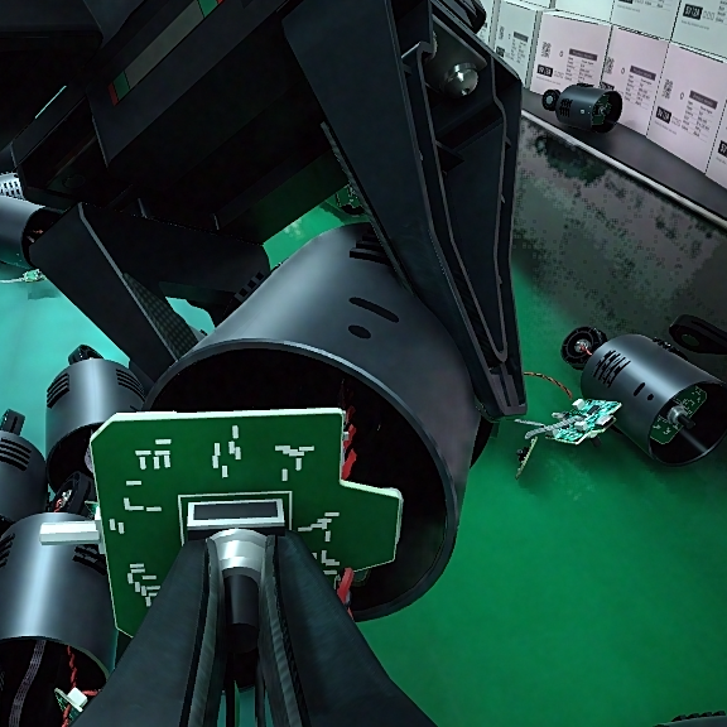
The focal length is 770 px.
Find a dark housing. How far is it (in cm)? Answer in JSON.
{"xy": [673, 423], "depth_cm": 44.3}
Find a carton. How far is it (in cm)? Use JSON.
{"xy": [627, 76], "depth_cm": 105.4}
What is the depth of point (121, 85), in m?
0.159
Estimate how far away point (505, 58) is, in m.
1.350
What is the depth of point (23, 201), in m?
0.658
